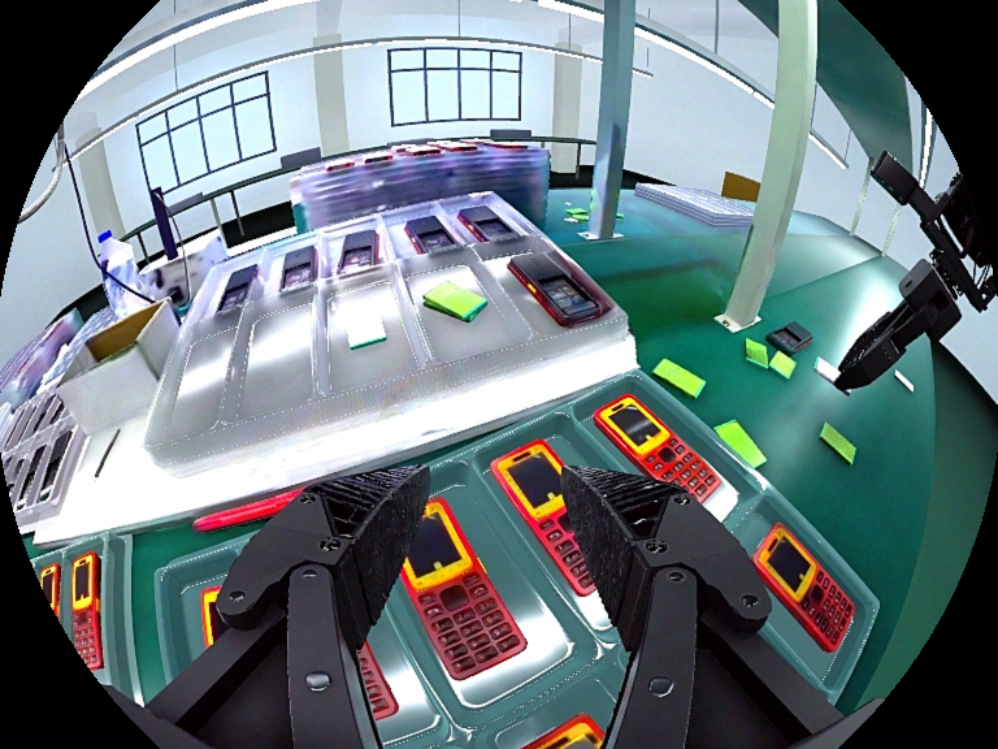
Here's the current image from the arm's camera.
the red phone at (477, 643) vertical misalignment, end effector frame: Down by 112 mm.
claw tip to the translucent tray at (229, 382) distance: 261 mm.
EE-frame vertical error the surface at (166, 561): Down by 121 mm.
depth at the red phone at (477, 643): 155 mm.
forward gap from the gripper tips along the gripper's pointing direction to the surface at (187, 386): 119 mm.
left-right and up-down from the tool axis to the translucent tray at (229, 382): Left by 236 mm / up by 21 mm.
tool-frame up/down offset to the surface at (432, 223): Up by 215 mm.
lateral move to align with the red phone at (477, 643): Left by 11 mm.
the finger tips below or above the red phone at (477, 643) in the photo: Above.
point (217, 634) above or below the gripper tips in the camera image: Below.
